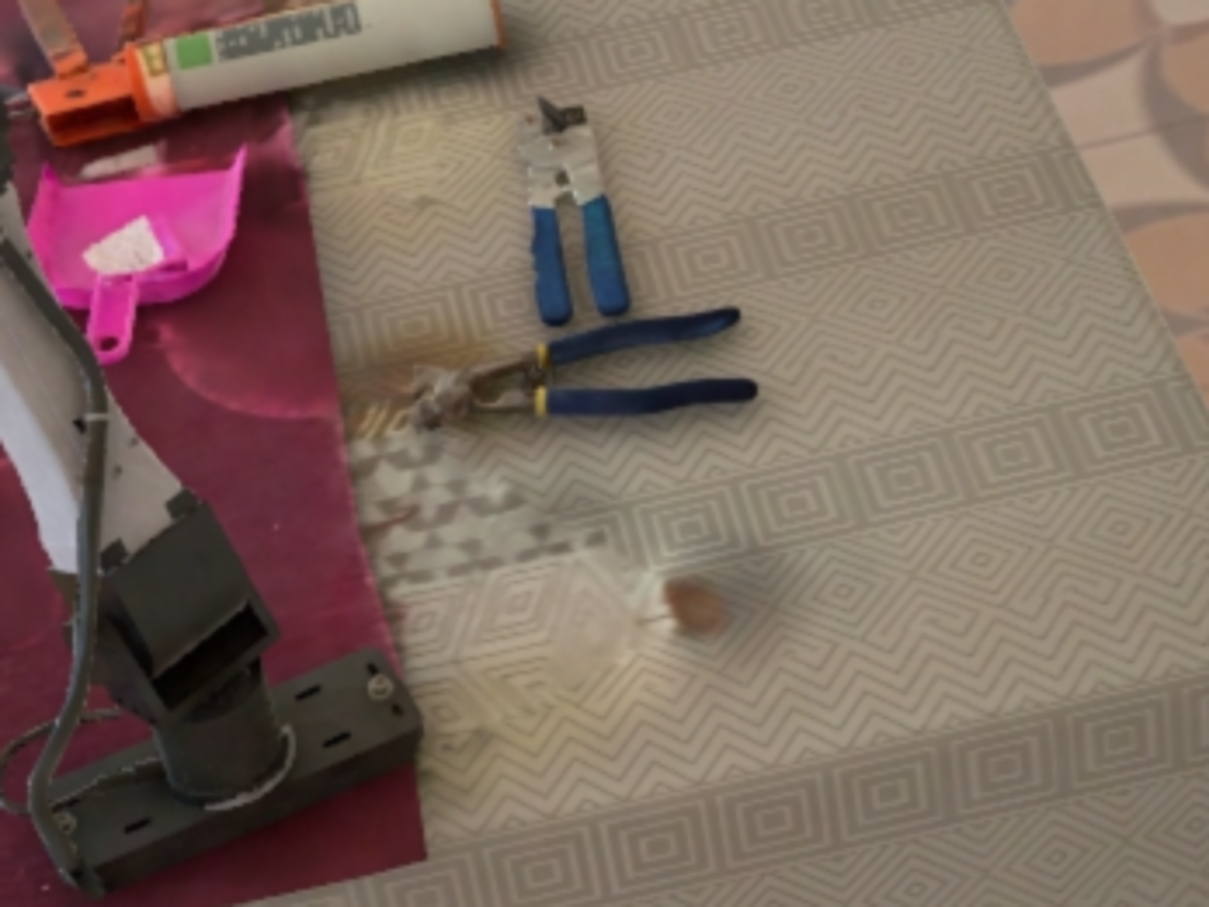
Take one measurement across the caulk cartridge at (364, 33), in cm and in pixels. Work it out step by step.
Real size ≈ 20.9 cm
Edge pixels: (170, 75), (492, 7)
Size in the image = √((492 − 170)² + (75 − 7)²) = 329 px
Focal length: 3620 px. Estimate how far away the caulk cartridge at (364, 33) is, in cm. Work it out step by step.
Distance from the camera = focal length × real size ÷ size in the image = 3620 × 20.9 ÷ 329 = 230.0 cm
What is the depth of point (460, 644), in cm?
192.2
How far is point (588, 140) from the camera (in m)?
2.230
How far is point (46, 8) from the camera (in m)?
2.398
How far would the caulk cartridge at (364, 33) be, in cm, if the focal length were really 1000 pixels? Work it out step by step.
Distance from the camera = focal length × real size ÷ size in the image = 1000 × 20.9 ÷ 329 = 63.5 cm
